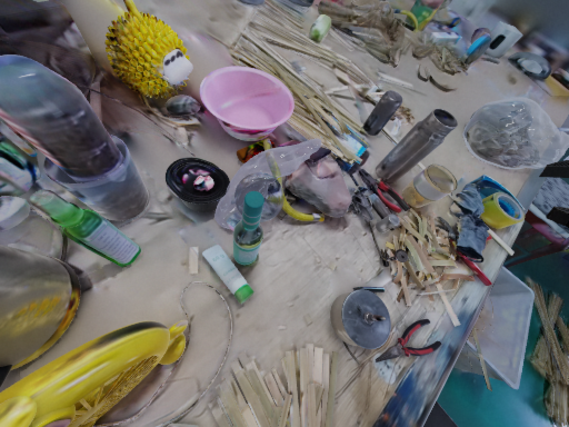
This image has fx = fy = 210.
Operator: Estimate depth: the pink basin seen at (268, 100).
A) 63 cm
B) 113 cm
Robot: A
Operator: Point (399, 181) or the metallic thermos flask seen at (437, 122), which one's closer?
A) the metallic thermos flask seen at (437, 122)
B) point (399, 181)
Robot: A
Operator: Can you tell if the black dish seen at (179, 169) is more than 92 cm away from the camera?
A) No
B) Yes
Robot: A
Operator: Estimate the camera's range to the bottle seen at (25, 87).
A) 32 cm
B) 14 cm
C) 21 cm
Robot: C
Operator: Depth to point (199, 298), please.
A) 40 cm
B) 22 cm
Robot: A
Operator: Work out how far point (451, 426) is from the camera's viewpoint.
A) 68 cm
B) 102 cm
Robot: A
